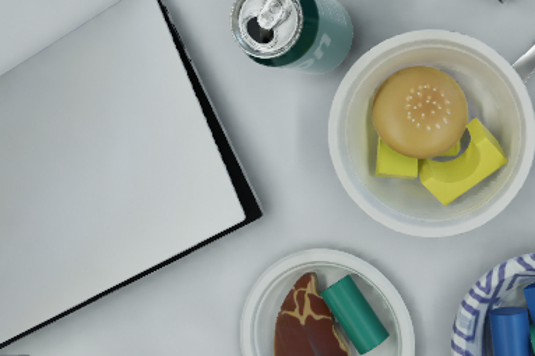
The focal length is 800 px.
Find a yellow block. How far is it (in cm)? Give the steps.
Pixel: (405, 165)
Opposite edges: (377, 156), (417, 160)
Size in pixels = √((417 − 377)² + (160 − 156)²) = 40 px
True size ≈ 3.1 cm
Distance from the camera = focal length × true size / size in pixels = 800 × 3.1 / 40 = 62.0 cm
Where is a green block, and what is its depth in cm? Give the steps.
Pixel: (362, 328)
Opposite edges: (334, 283), (375, 346)
Size in pixels = √((375 − 334)² + (346 − 283)²) = 75 px
True size ≈ 6.0 cm
Distance from the camera = focal length × true size / size in pixels = 800 × 6.0 / 75 = 64.0 cm
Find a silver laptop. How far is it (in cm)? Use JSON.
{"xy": [90, 191], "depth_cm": 69.7}
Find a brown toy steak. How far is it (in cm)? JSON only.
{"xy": [295, 324], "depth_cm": 67.4}
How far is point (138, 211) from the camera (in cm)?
67.9
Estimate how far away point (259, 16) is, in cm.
55.8
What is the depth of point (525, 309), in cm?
61.8
